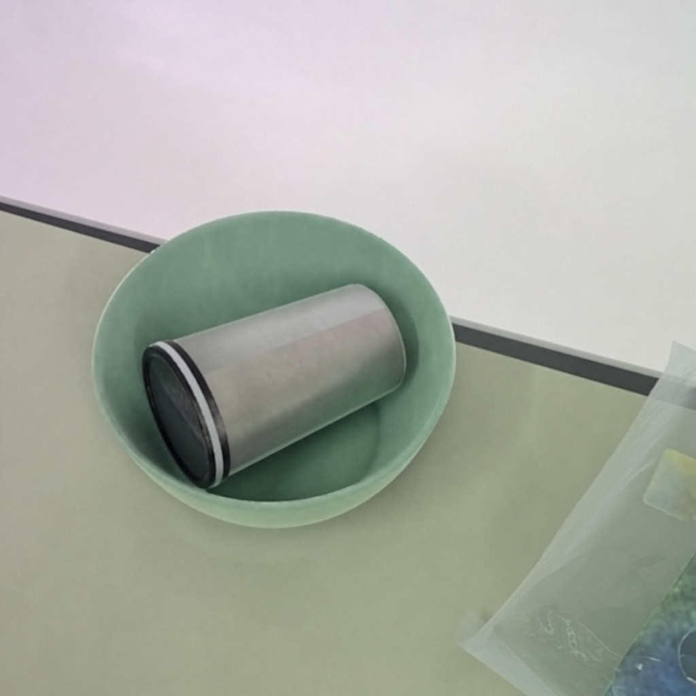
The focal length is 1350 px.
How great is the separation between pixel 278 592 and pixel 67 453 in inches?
4.15

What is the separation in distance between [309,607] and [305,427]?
67 millimetres

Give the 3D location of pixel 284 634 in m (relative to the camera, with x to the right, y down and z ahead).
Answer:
(-0.023, 0.106, 0.498)

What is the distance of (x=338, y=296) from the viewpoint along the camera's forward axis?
0.518 m

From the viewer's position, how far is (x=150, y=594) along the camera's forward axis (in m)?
0.507

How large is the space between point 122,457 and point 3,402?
0.190 ft

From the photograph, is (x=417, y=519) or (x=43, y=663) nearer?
(x=43, y=663)

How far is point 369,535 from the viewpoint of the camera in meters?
0.521

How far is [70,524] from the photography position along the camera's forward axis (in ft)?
1.716

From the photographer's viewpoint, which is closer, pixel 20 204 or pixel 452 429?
pixel 452 429

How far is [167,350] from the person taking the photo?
0.486 m

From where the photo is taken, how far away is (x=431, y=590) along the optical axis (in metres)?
0.508

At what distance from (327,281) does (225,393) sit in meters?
0.092

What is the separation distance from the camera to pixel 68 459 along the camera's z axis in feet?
1.771

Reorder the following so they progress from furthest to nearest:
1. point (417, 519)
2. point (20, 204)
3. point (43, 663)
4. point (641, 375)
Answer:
point (20, 204) > point (641, 375) > point (417, 519) > point (43, 663)

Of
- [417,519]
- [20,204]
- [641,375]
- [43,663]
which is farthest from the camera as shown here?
[20,204]

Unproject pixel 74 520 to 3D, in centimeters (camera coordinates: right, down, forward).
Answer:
(-10.6, 6.7, 52.4)

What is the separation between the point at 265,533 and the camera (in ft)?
1.712

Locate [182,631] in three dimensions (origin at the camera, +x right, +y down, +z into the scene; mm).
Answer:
(-61, 105, 498)

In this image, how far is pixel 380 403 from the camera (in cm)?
54.7

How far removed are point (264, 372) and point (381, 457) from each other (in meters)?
0.068

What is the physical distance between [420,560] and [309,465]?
58 mm

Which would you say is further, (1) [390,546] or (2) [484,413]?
(2) [484,413]
